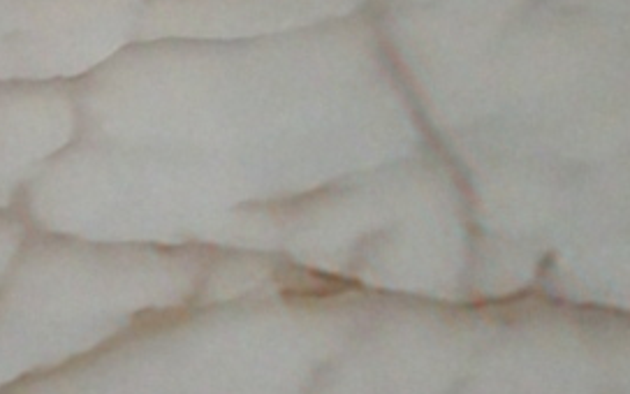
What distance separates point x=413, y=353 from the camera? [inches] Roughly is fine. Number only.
40
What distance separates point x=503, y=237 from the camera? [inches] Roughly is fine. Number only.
43
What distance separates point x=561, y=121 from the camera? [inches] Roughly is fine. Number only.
45
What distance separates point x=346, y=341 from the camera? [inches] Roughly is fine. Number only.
40
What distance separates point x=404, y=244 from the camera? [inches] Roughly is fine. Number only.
42
